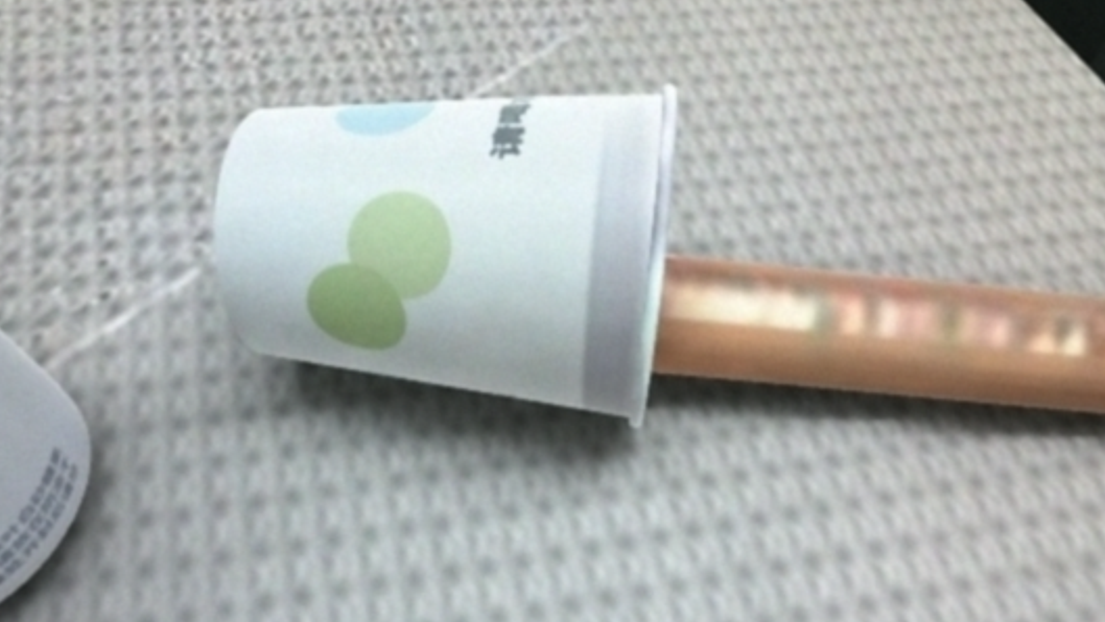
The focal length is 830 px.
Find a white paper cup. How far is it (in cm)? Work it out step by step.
Position in the image: (508, 197)
Endpoints: (215, 207), (664, 257)
Apparent span = √((664 − 215)² + (257 − 207)²) = 452 px
Physical span ≈ 8.7 cm
Distance = focal length × physical span ÷ apparent span = 830 × 8.7 ÷ 452 = 16.0 cm
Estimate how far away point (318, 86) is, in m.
0.25
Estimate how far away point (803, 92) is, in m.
0.26
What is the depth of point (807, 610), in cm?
17.7
